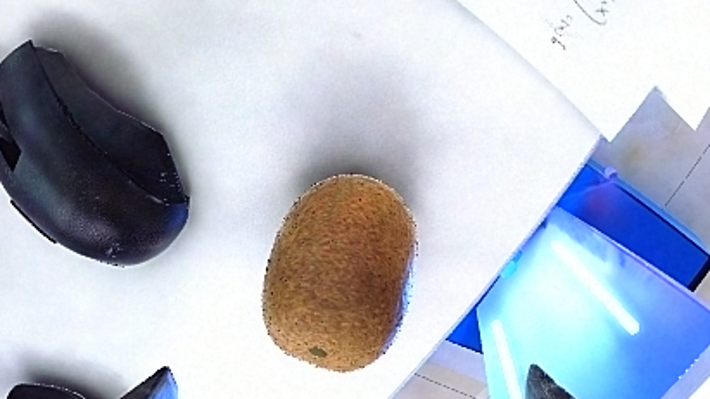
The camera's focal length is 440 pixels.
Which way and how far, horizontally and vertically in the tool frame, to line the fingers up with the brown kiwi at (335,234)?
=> Left: 0.3 cm, then up: 2.3 cm.
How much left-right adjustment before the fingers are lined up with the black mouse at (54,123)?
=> Left: 11.1 cm.
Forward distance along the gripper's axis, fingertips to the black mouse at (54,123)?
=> 5.6 cm.
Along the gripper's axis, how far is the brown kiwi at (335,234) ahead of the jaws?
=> 4.0 cm.
